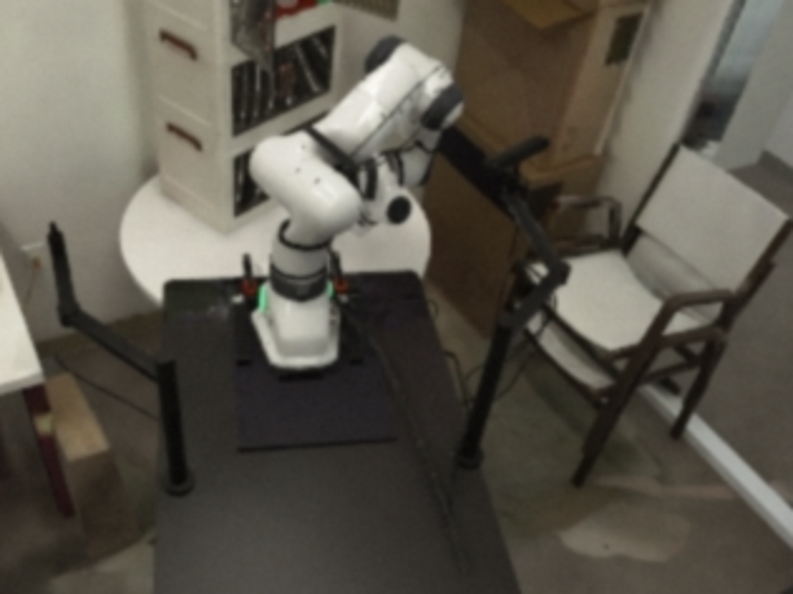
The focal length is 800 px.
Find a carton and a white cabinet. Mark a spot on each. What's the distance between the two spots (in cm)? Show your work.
Carton: pixel (84, 449), depth ≈ 207.6 cm
White cabinet: pixel (235, 79), depth ≈ 202.7 cm
Difference across the image ≈ 102.9 cm
Depth difference = 207.6 - 202.7 = 4.9 cm
Total distance = √(difference across the image² + depth difference²) = √(102.9² + 4.9²) = 103.0 cm
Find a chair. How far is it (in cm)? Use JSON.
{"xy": [691, 184], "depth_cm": 248.7}
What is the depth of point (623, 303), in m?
2.52
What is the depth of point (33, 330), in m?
2.82
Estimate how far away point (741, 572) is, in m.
2.45
